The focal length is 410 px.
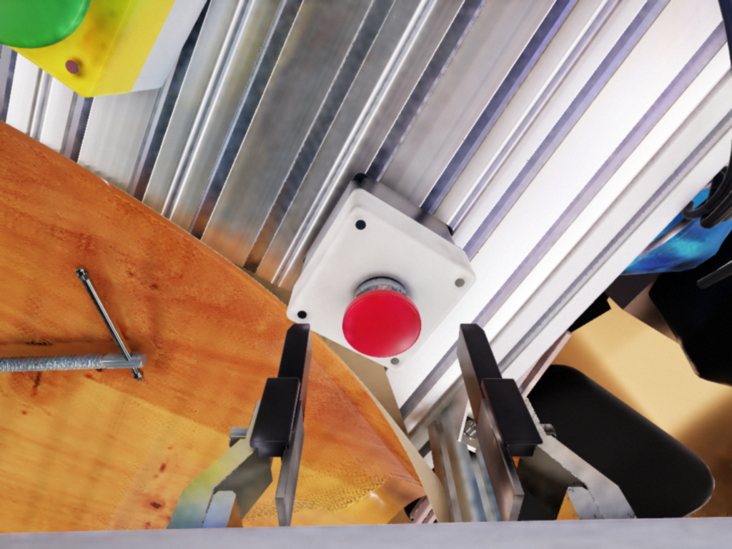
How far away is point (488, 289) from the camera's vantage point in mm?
282

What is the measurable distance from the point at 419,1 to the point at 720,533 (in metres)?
0.231

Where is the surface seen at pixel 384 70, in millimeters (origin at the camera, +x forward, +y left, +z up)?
(220, -10, 110)

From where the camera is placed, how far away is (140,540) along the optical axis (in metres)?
0.086

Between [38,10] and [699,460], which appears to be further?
[699,460]

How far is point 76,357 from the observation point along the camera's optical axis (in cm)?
29.0

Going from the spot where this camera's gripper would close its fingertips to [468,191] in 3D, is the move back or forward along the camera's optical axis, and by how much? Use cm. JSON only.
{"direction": "forward", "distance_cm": 7.6}

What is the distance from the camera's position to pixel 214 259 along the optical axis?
257 mm

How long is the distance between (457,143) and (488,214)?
55 millimetres

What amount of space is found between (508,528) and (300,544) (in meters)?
0.044

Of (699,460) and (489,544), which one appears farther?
(699,460)

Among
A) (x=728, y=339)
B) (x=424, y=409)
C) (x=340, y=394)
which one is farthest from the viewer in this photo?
(x=728, y=339)

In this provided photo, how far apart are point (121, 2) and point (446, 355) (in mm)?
280

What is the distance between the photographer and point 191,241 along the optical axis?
254mm

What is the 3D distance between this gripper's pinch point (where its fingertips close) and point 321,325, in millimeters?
49

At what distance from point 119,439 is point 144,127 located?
0.866 ft

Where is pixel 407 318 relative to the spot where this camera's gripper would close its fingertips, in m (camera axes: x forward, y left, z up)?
(0.005, -0.011, 0.009)

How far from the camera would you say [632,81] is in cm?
22.2

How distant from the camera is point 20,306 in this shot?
0.938 ft

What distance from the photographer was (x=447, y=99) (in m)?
0.226

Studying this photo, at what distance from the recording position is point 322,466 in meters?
0.362

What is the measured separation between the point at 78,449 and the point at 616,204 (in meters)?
0.458

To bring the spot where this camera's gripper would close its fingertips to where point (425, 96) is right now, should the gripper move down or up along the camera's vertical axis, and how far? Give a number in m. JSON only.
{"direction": "up", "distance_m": 0.130}

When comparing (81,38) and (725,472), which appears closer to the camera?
(81,38)

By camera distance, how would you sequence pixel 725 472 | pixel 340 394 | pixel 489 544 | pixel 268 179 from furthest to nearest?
pixel 725 472 → pixel 340 394 → pixel 268 179 → pixel 489 544

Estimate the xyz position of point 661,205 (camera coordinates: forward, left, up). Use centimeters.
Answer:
(25.4, -18.4, 4.3)

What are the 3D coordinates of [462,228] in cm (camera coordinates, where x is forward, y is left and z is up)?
(26.1, -6.1, 2.9)
